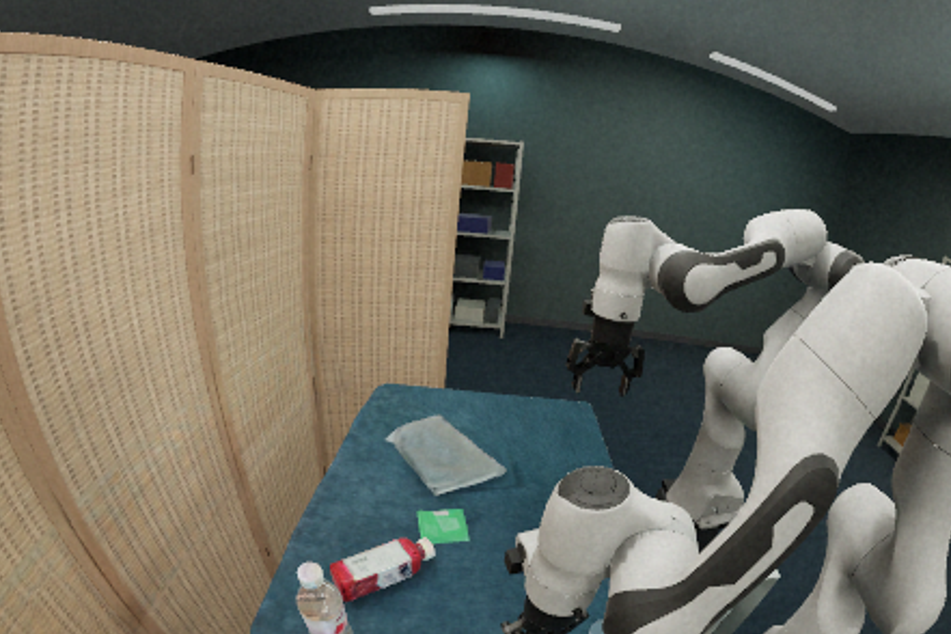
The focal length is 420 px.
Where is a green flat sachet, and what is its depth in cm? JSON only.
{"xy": [436, 520], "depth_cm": 83.7}
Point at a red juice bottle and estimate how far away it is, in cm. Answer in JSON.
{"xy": [397, 561], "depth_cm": 67.0}
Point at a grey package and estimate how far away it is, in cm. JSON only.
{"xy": [466, 462], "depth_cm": 99.9}
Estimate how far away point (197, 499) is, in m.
0.860
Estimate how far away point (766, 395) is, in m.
0.295
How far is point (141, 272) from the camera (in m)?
0.620
